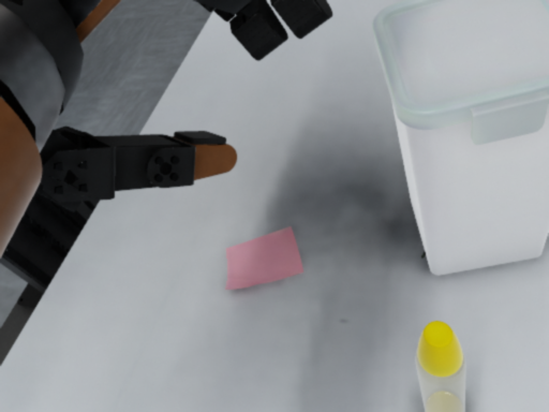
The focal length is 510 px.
The scene depth at the yellow cap at column 431, row 357 is 228 millimetres.
The segment joining the pink card at column 254, row 259 and the spot at pixel column 79, row 367 has a length of 174 millimetres.
When the pink card at column 254, row 259 and the translucent glue tube at column 454, row 385 are compared by distance to the camera, the closer is the translucent glue tube.
From the lens, the spot at pixel column 459, row 76 is about 256 millimetres away.
